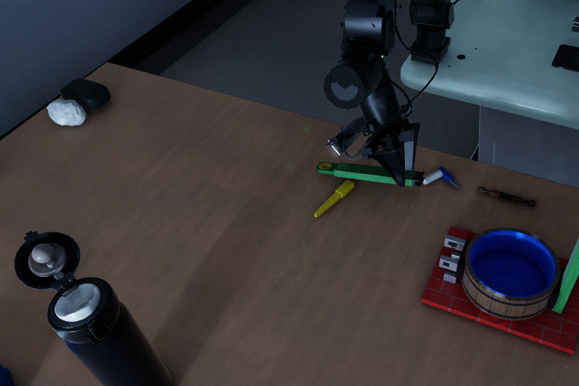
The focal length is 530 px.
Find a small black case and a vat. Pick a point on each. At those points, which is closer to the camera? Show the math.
Small black case: pixel (81, 92), depth ≈ 108.2 cm
Vat: pixel (489, 285), depth ≈ 72.1 cm
Depths: 72.1 < 108.2
Closer to the camera: vat
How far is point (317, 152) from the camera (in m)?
0.96
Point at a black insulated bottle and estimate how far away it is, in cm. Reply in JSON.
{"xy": [136, 371], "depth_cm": 58.0}
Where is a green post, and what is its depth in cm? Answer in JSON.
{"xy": [365, 171], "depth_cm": 85.4}
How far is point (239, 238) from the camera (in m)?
0.83
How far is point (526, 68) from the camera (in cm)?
109.1
